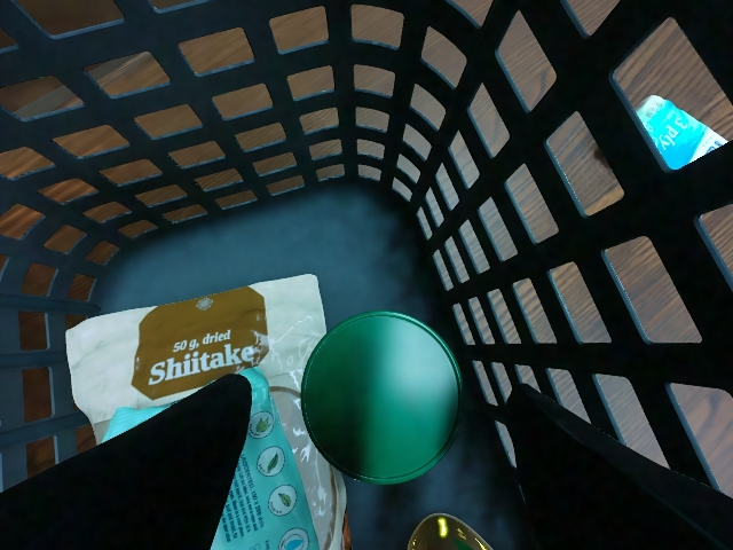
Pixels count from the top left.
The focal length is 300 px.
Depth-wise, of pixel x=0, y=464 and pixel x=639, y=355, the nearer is pixel x=639, y=355.
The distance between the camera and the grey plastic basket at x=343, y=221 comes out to 22.5 centimetres.
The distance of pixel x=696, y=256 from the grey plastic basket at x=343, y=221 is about 18.9 centimetres.
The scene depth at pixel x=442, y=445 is 11.7 centimetres.
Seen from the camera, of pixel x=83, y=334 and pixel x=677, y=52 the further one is pixel x=677, y=52.
